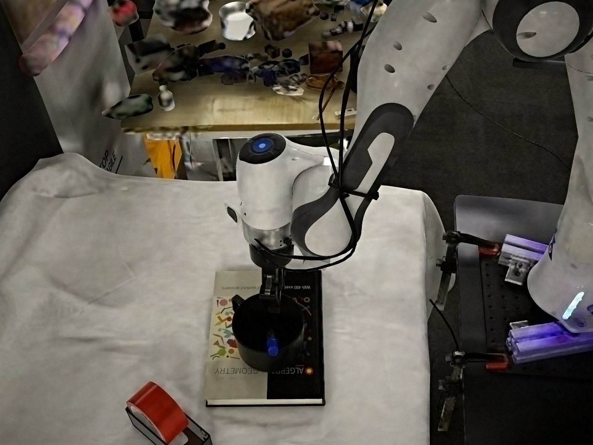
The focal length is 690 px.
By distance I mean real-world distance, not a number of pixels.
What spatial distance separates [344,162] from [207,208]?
27.28 inches

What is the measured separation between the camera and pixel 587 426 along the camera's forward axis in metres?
1.155

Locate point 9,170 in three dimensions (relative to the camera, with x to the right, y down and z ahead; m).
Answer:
(-0.633, -0.114, 1.532)

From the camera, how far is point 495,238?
1.434 metres

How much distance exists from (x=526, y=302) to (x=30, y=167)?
1137mm

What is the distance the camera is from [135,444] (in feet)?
3.917

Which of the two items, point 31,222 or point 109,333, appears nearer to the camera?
point 109,333

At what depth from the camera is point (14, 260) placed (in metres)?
1.375

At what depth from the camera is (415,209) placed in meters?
1.526

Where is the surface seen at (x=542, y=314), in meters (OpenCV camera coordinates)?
(0.461, 0.171, 1.298)

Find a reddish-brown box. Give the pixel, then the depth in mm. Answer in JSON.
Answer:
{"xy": [321, 58], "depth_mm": 1720}

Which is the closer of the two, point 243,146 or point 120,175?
point 243,146

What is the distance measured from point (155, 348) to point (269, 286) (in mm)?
314

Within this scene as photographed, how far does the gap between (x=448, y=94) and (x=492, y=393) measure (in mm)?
1933

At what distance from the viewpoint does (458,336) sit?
2141 mm

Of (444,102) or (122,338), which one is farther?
(444,102)

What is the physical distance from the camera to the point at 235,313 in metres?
1.223

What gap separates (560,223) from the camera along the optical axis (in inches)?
44.69
